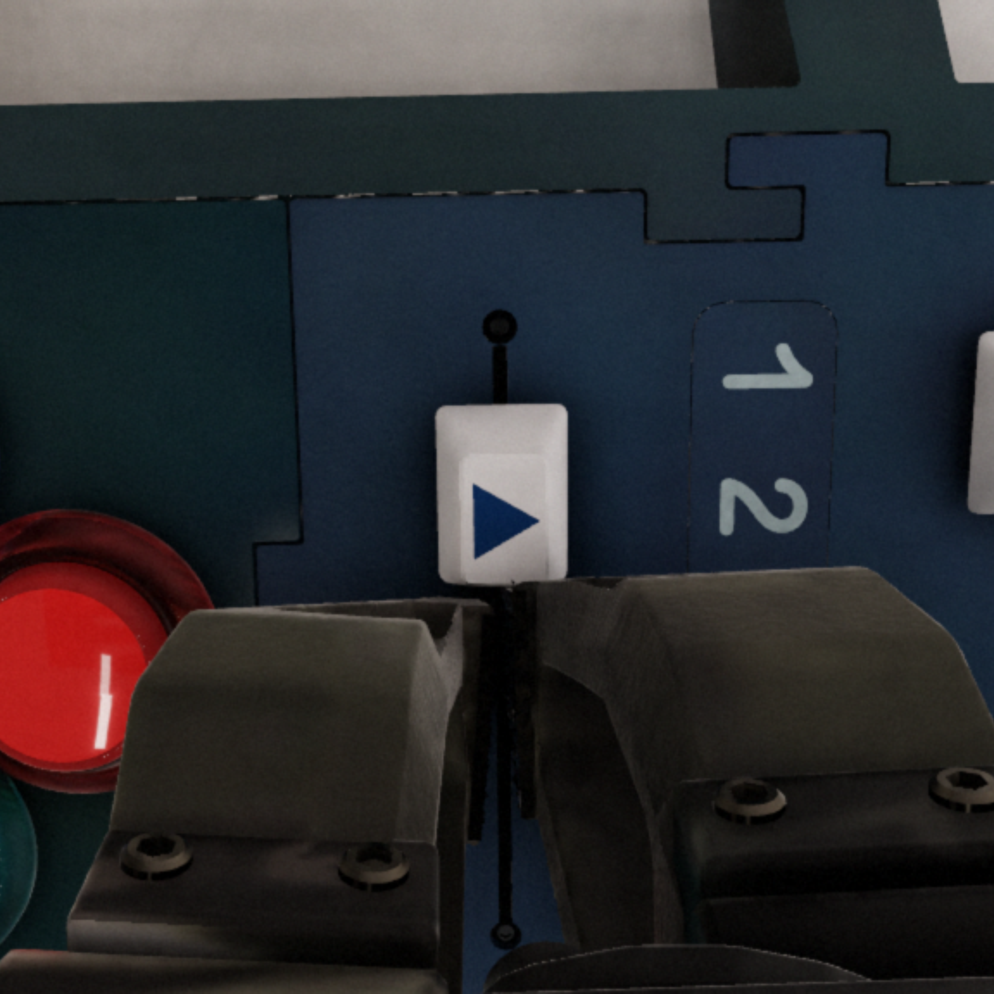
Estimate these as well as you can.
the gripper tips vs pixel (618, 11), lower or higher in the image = Lower
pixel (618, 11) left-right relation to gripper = Right
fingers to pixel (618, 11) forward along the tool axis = 2.9 inches
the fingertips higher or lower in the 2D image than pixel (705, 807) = Higher
